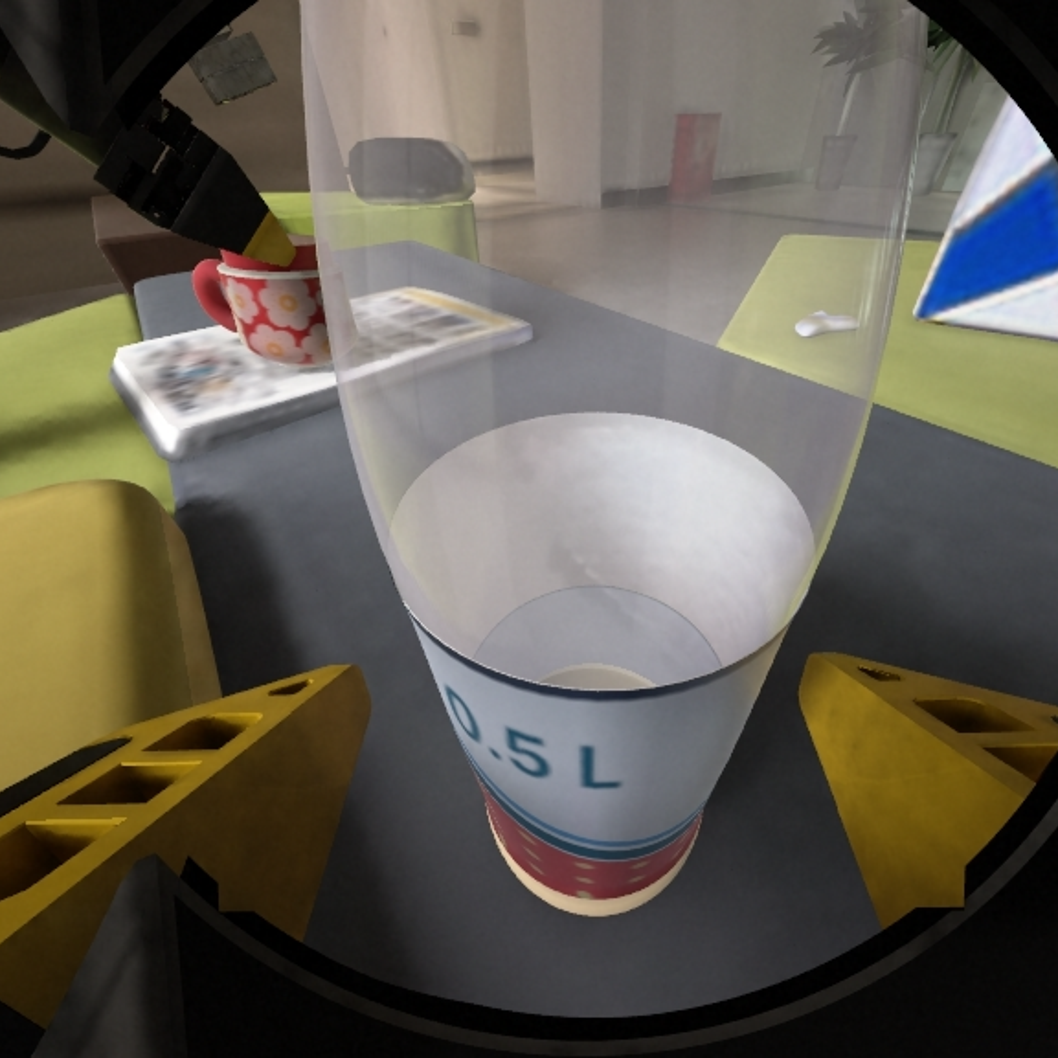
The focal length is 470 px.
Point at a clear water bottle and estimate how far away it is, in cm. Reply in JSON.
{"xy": [607, 327], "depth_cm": 3.0}
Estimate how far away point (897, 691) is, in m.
0.077
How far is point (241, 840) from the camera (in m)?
0.065
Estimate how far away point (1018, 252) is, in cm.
42.9
